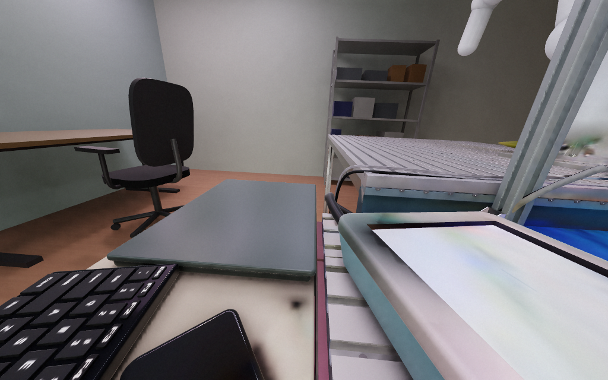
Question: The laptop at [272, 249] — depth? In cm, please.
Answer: 20.9 cm

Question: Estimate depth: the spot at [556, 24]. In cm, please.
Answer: 56.0 cm

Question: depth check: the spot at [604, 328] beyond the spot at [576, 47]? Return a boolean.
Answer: false

